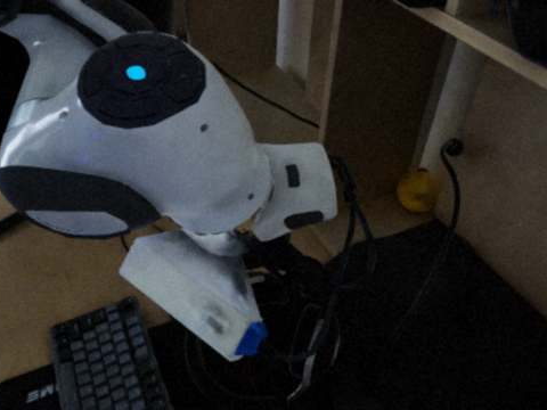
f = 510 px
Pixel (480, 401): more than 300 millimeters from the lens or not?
Yes
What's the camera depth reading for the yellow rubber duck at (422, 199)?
985 millimeters
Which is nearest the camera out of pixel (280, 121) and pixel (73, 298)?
Pixel (73, 298)
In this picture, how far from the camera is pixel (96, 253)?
920 millimeters
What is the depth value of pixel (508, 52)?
485 millimeters
